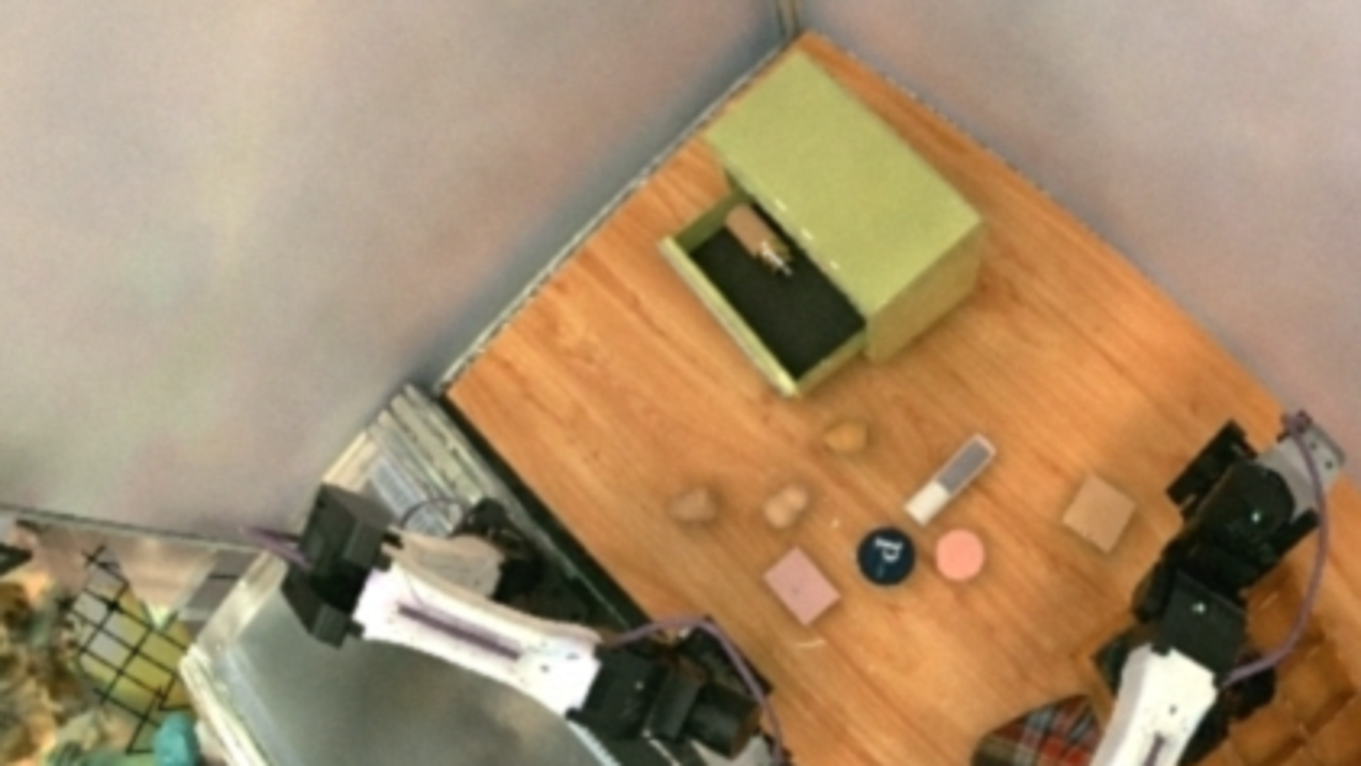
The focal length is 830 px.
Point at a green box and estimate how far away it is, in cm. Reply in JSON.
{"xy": [916, 256], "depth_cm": 74.2}
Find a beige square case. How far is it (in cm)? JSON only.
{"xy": [1094, 509], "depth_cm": 83.3}
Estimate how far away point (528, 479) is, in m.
1.006
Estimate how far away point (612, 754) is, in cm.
92.1
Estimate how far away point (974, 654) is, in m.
0.851
